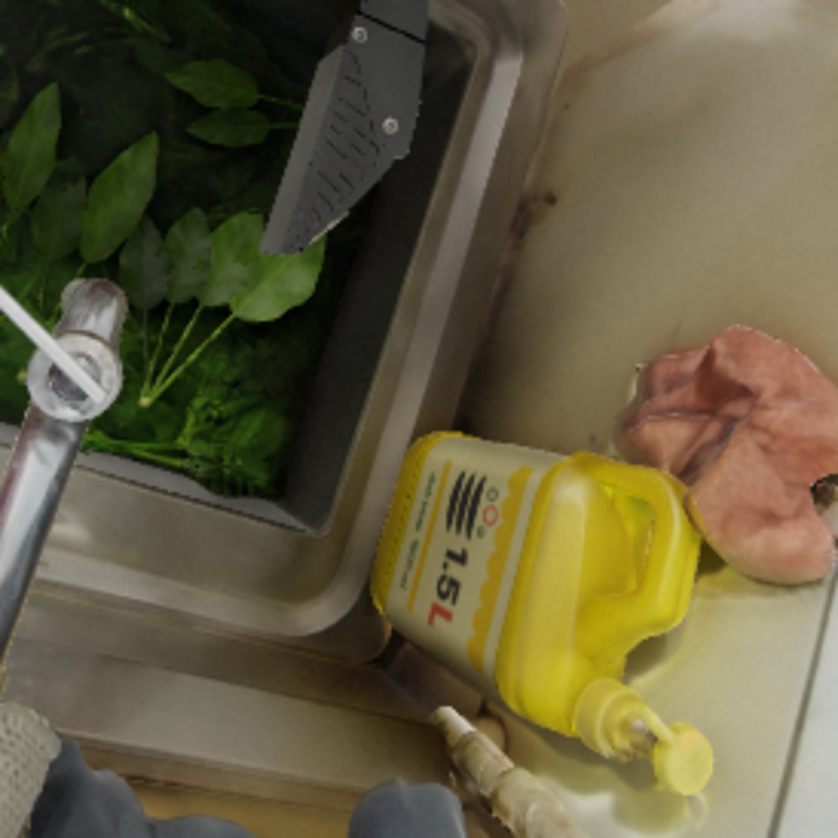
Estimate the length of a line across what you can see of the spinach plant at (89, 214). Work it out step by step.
True span ~ 6.1 cm
Edges: (67, 188), (118, 247)
Span in the image = sqrt((118 - 67)**2 + (247 - 188)**2) = 78 px
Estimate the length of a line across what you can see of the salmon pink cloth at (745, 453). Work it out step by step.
True span ~ 9.0 cm
Edges: (688, 516), (821, 373)
Span in the image = sqrt((821 - 688)**2 + (516 - 373)**2) = 195 px
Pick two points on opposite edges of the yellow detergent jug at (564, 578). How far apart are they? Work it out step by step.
True span ~ 14.2 cm
Edges: (529, 721), (596, 452)
Span in the image = sqrt((596 - 529)**2 + (721 - 452)**2) = 277 px
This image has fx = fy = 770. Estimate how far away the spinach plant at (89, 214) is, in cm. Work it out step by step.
Depth = focal length * true span / span in the image = 770 * 6.1 / 78 = 60.2 cm
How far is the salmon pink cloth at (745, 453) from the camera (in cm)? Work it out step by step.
Depth = focal length * true span / span in the image = 770 * 9.0 / 195 = 35.5 cm
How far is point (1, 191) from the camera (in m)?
0.61
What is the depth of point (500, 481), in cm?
45.4
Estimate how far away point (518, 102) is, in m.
0.62
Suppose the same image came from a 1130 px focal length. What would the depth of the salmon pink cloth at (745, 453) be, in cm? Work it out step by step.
Depth = focal length * true span / span in the image = 1130 * 9.0 / 195 = 52.2 cm
